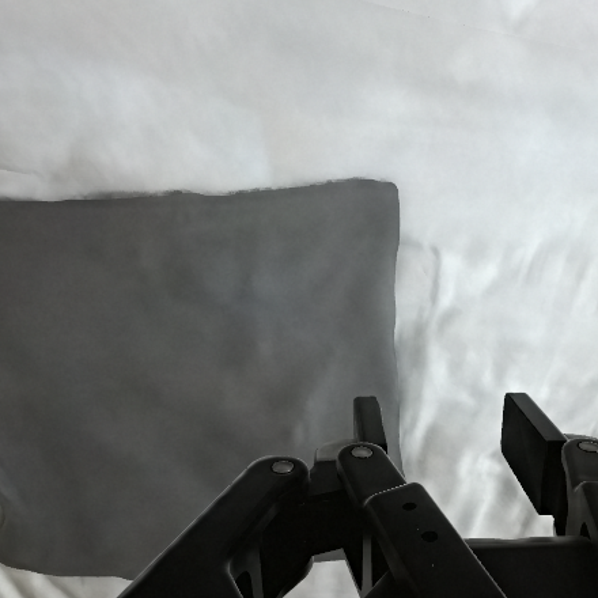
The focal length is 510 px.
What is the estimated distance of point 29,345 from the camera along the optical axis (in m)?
0.349

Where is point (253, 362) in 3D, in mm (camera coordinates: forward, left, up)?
(344, 30, -44)

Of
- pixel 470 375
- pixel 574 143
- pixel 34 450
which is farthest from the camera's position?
pixel 34 450

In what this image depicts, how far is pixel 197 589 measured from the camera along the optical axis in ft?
0.254

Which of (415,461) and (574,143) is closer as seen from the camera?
(574,143)

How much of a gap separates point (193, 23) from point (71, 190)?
119mm

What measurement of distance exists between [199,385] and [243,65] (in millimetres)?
197

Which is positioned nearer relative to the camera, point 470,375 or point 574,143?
point 574,143

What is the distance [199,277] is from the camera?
32.7 cm

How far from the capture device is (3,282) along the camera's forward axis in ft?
1.106

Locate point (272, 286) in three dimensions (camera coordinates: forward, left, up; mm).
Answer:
(328, 16, 6)

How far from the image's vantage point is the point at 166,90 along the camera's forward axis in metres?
0.304

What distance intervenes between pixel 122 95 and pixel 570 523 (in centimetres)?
30.2

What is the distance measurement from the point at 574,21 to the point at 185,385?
1.037ft

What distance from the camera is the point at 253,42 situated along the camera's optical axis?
294mm

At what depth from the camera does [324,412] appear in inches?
13.97

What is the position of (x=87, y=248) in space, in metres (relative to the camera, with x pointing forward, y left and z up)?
(0.328, 0.126, 0.028)

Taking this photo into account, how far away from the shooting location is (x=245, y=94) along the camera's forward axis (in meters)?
0.302

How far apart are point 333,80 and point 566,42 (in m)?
0.129

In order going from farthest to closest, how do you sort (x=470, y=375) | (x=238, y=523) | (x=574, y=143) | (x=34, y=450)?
1. (x=34, y=450)
2. (x=470, y=375)
3. (x=574, y=143)
4. (x=238, y=523)

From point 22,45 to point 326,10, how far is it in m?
0.161

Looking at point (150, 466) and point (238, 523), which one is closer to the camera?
point (238, 523)

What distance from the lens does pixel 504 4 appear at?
0.280 metres
